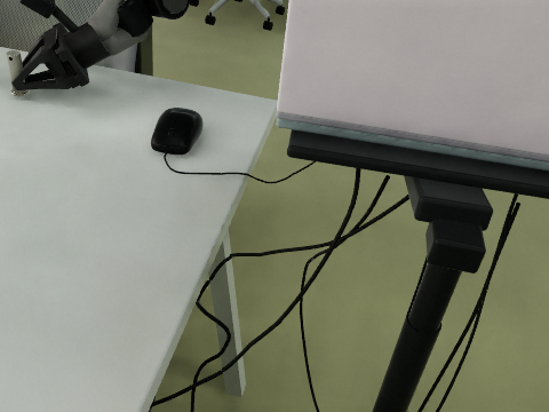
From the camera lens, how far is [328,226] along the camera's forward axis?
1.921 m

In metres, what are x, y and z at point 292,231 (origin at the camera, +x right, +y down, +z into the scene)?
(0.060, 0.086, 1.872)

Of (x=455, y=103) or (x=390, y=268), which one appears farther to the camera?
(x=390, y=268)

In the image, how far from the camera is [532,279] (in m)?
1.808

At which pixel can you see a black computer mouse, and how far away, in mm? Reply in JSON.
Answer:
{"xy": [189, 124], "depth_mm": 799}

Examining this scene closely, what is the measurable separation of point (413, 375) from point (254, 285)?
1.149 m

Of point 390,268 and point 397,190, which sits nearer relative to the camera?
point 390,268

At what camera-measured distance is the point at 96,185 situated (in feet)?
2.317

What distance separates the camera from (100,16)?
2.726ft

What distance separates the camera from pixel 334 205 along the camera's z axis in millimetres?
2025

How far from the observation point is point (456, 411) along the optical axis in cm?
136.5

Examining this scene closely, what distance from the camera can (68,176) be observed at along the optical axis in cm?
71.5

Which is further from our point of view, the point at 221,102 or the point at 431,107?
the point at 221,102

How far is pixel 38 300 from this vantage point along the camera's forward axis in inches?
21.46

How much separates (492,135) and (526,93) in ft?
0.152

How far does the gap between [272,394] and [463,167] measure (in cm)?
101.4

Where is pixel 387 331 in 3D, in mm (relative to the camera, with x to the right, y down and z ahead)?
(314, 349, 1556)

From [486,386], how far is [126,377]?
1.211m
